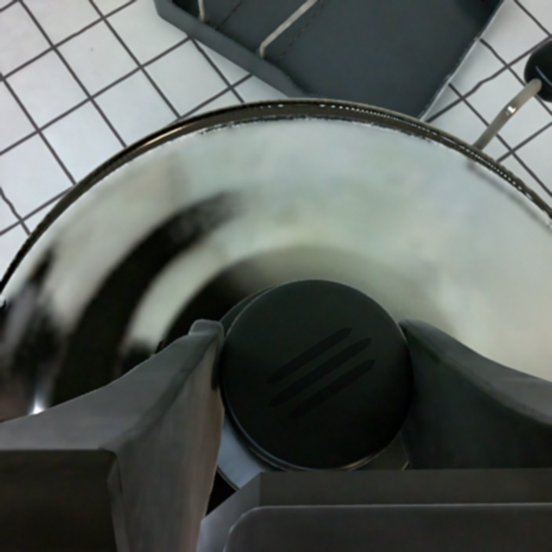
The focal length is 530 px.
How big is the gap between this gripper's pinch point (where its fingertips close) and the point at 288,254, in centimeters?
3.3

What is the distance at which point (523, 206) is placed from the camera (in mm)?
157

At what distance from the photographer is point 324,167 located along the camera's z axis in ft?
0.505

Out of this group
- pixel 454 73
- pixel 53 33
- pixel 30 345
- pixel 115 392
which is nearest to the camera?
pixel 115 392

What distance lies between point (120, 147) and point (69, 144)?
0.033 m

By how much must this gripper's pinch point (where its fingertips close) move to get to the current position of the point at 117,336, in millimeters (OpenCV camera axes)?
(-48, -2, 19)

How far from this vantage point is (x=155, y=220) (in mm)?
148

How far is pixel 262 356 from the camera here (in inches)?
3.86

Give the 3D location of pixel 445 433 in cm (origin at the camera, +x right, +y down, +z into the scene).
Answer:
(2.7, 2.5, 8.5)

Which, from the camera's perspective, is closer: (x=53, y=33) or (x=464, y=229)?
(x=464, y=229)

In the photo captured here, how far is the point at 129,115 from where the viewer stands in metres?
0.343

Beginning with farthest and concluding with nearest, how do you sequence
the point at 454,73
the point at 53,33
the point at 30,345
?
1. the point at 53,33
2. the point at 454,73
3. the point at 30,345

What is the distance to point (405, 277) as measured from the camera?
13.7 cm

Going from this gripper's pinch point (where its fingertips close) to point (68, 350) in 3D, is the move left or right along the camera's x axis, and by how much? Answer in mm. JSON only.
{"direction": "left", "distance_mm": 60}

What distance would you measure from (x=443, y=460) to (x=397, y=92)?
0.302 m

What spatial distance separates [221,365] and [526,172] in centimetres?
29.9

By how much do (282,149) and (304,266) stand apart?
4.1 centimetres

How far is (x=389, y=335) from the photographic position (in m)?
0.100

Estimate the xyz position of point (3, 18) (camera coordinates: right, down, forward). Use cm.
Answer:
(-18.5, -17.5, 36.1)

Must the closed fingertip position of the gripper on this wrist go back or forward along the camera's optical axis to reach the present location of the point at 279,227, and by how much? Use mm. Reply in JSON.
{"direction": "forward", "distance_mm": 28}

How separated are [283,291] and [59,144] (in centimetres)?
28.7

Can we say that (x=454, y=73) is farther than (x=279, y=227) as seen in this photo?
Yes

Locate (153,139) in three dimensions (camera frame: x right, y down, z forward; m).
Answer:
(-0.046, -0.051, 0.199)

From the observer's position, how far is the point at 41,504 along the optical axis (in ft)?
0.141

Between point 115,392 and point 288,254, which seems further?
point 288,254

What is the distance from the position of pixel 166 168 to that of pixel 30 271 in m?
0.049

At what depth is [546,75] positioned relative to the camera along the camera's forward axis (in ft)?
0.588
